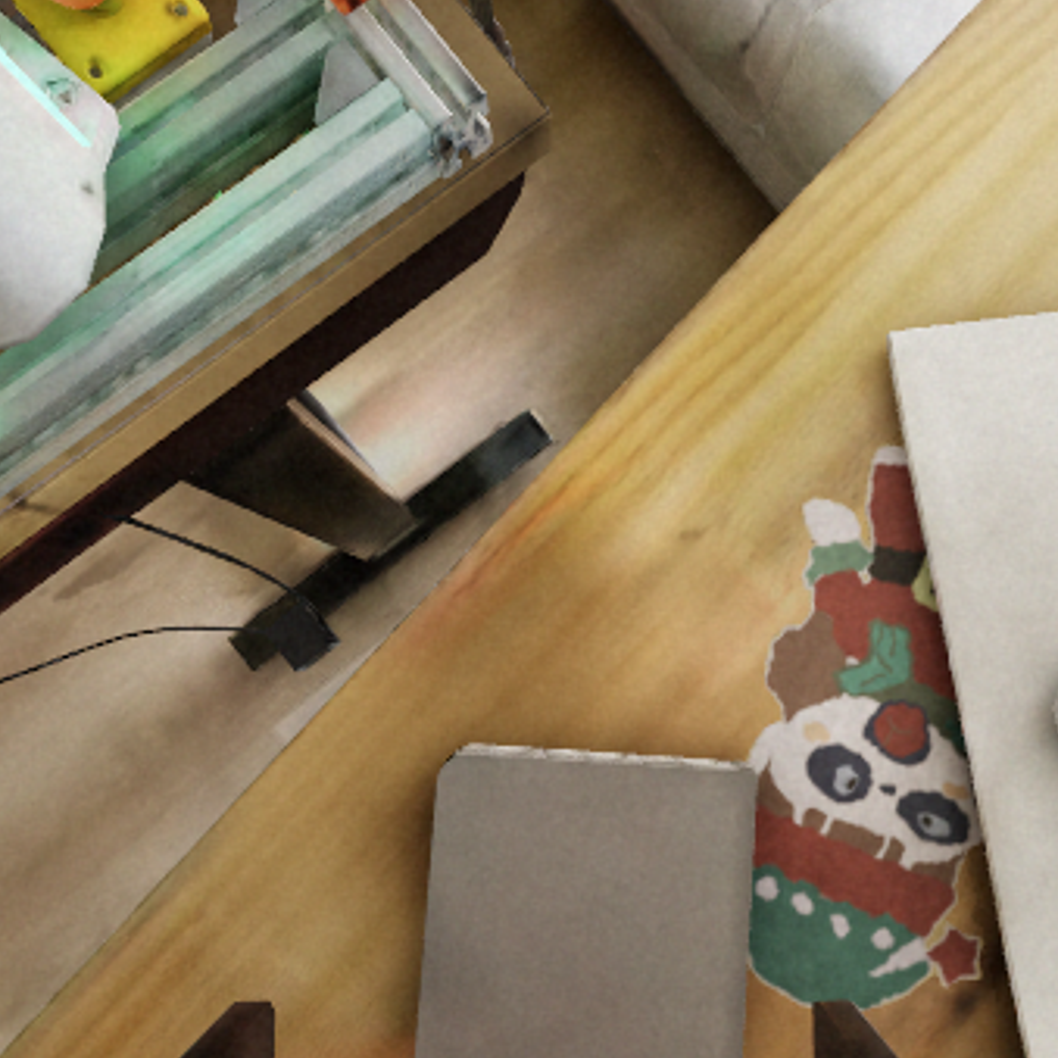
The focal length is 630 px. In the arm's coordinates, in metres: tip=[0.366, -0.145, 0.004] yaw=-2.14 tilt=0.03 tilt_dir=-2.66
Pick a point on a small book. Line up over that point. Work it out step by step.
Small book: pixel (529, 975)
Spot straight below the gripper: (548, 953)
Error right in the picture ~ -0.004 m
Error up in the picture ~ -0.005 m
Picture right, in the arm's axes = (cos(yaw), sin(yaw)) = (cos(-2.14), sin(-2.14)) = (-0.539, -0.842)
Picture up, in the arm's axes = (-sin(yaw), cos(yaw)) = (0.842, -0.539)
Move = error right * picture right + error up * picture up = -0.004 * (-0.539, -0.842) + (-0.005) * (0.842, -0.539) = (-0.002, 0.006) m
Goal = tip + move = (0.366, -0.145) + (-0.002, 0.006) = (0.364, -0.139) m
Length of the move = sqrt((-0.002)**2 + 0.006**2) = 0.006 m
Lined up before the move (within 0.02 m)? 0.006 < 0.02, so yes
